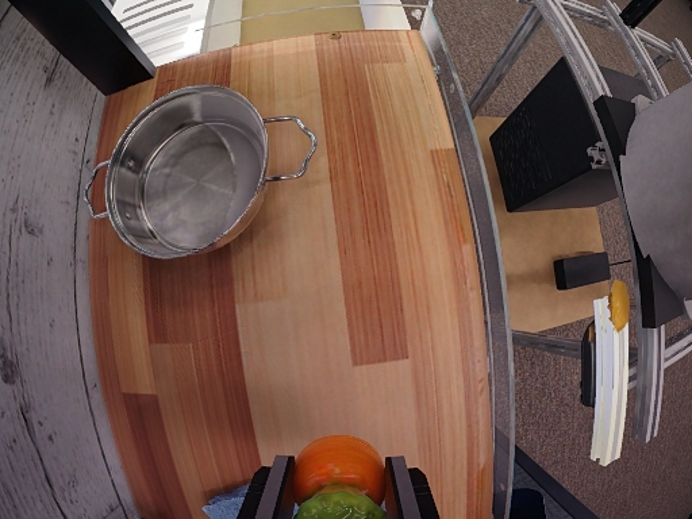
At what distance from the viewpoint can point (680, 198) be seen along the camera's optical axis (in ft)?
0.370

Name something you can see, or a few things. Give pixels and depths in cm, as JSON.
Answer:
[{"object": "steel pot", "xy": [187, 183], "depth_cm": 17.1}]

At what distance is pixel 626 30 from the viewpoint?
0.211 meters

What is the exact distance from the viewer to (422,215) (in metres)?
0.172

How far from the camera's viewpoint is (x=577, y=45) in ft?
0.642

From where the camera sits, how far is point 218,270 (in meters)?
0.166

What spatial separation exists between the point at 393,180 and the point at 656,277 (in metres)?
0.195

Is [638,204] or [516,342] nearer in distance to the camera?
[638,204]

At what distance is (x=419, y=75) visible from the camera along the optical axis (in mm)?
184

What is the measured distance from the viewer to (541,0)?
0.712 ft

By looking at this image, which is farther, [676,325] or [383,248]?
[676,325]

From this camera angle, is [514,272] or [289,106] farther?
[514,272]

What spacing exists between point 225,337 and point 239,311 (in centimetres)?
1.7

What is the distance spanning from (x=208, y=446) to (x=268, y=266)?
114 mm

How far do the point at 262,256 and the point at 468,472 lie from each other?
178mm

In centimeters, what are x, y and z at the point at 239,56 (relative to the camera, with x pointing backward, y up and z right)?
(-18.3, 14.2, -7.4)

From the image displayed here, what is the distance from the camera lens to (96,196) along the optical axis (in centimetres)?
17.0

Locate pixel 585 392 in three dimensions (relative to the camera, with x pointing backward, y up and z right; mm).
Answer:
(-180, -101, 182)
